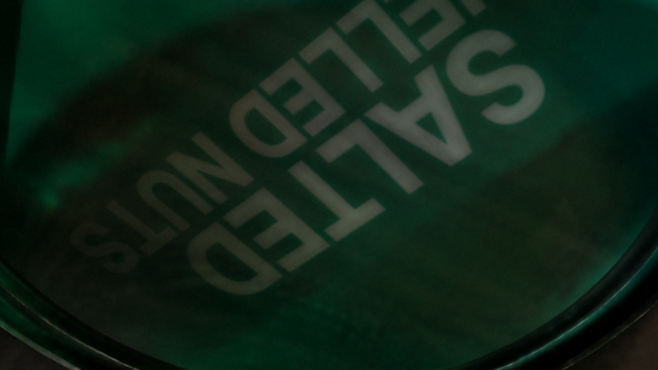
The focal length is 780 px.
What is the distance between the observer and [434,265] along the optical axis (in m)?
0.084

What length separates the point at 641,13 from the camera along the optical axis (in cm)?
6.6

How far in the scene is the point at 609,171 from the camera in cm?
7.6

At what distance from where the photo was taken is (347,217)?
81 mm

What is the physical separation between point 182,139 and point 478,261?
0.034 m

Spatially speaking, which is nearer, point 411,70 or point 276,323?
point 411,70

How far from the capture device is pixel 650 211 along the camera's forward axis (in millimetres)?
79

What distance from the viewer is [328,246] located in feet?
0.272

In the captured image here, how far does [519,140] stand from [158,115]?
34 millimetres

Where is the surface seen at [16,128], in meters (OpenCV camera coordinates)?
(-0.030, -0.005, 0.075)

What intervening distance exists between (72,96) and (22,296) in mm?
27

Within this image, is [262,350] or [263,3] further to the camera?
[262,350]

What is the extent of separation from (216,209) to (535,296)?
0.036 m

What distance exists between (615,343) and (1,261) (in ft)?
0.242

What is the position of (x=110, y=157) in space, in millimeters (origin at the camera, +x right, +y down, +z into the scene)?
(-21, -3, 77)

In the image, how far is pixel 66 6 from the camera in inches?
2.67

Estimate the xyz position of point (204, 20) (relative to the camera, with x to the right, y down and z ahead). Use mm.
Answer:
(-11, -14, 68)

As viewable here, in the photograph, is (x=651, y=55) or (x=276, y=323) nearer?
(x=651, y=55)

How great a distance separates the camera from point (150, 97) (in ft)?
0.239

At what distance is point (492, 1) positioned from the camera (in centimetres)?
6.6

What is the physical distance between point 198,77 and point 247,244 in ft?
0.066
